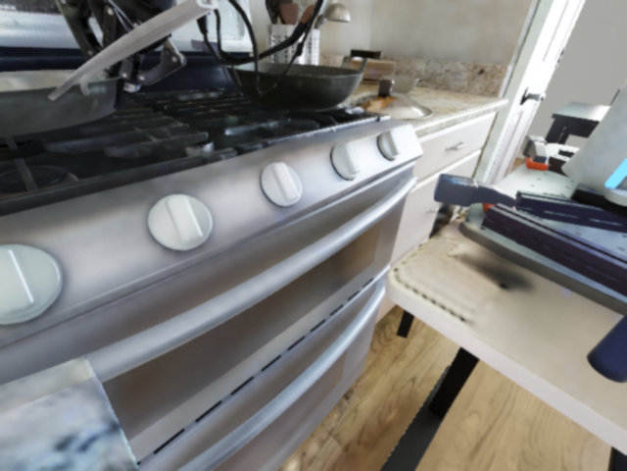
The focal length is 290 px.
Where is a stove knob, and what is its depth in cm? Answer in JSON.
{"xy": [182, 213], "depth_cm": 27.4}
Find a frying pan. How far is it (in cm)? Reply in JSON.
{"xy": [66, 94], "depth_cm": 29.7}
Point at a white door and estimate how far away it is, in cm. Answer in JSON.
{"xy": [565, 22], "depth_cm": 120.0}
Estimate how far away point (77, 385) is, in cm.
22.3
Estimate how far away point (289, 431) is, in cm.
73.0
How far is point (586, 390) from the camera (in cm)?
20.1
